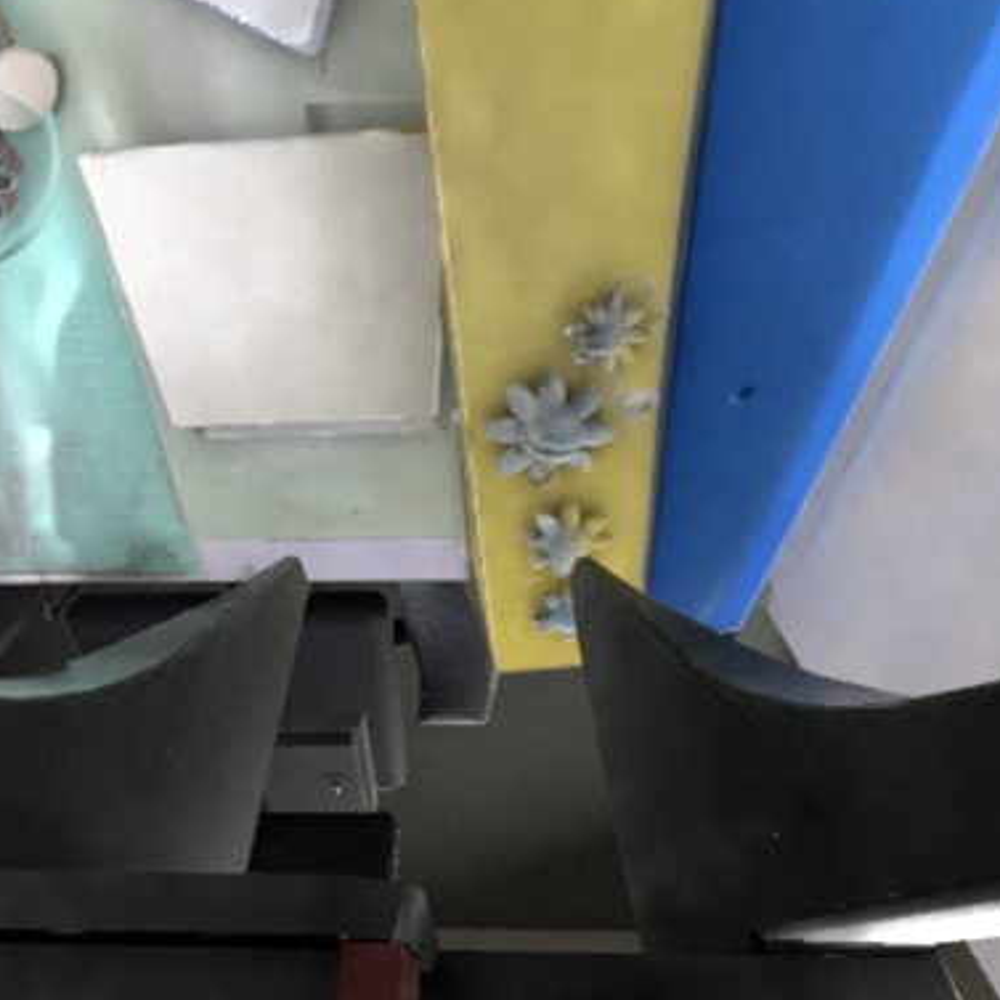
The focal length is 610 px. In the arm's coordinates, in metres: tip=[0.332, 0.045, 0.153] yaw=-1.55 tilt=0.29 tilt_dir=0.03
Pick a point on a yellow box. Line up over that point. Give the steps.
Yellow box: at (545, 179)
Spot straight below the gripper: (445, 352)
Offset right in the image: about 0.026 m
Offset up in the image: about 0.071 m
Image right, in the arm's axes = (cos(yaw), sin(yaw)) = (cos(-1.55), sin(-1.55)) = (0.021, -1.000)
Image up, in the arm's axes = (-sin(yaw), cos(yaw)) = (1.000, 0.021)
Move = offset right * image right + offset up * image up = 0.026 * (0.021, -1.000) + 0.071 * (1.000, 0.021) = (0.072, -0.025) m
Goal = tip + move = (0.332, 0.045) + (0.072, -0.025) = (0.404, 0.020) m
Length of the move = sqrt(0.072^2 + (-0.025)^2) = 0.076 m
Already lined up (within 0.02 m)? 0.076 >= 0.02, so no
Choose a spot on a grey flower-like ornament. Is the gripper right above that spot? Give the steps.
Grey flower-like ornament: at (611, 324)
Spot straight below the gripper: (445, 352)
Offset right in the image: about 0.048 m
Offset up in the image: about 0.037 m
Image right, in the arm's axes = (cos(yaw), sin(yaw)) = (cos(-1.55), sin(-1.55)) = (0.021, -1.000)
Image up, in the arm's axes = (-sin(yaw), cos(yaw)) = (1.000, 0.021)
Move = offset right * image right + offset up * image up = 0.048 * (0.021, -1.000) + 0.037 * (1.000, 0.021) = (0.038, -0.047) m
Goal = tip + move = (0.332, 0.045) + (0.038, -0.047) = (0.370, -0.002) m
Length of the move = sqrt(0.038^2 + (-0.047)^2) = 0.060 m
Lined up (within 0.02 m)? 0.060 >= 0.02, so no
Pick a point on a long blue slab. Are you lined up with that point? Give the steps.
Long blue slab: at (874, 163)
Spot straight below the gripper: (445, 352)
Offset right in the image: about 0.108 m
Offset up in the image: about 0.075 m
Image right, in the arm's axes = (cos(yaw), sin(yaw)) = (cos(-1.55), sin(-1.55)) = (0.021, -1.000)
Image up, in the arm's axes = (-sin(yaw), cos(yaw)) = (1.000, 0.021)
Move = offset right * image right + offset up * image up = 0.108 * (0.021, -1.000) + 0.075 * (1.000, 0.021) = (0.077, -0.106) m
Goal = tip + move = (0.332, 0.045) + (0.077, -0.106) = (0.409, -0.061) m
Length of the move = sqrt(0.077^2 + (-0.106)^2) = 0.131 m
Lined up (within 0.02 m)? 0.131 >= 0.02, so no
